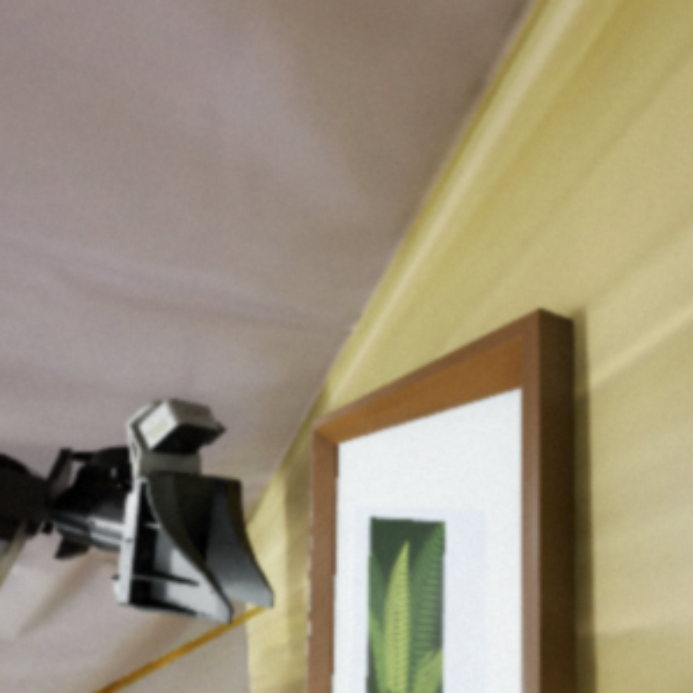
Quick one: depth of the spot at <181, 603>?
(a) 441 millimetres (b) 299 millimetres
b
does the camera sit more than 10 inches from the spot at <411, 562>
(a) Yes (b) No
b
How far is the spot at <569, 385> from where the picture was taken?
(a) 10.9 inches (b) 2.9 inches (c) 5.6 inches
c
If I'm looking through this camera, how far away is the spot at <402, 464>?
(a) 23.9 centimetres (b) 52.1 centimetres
a
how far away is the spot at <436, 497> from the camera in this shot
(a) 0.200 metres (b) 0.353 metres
a
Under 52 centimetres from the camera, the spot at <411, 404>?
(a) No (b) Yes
b
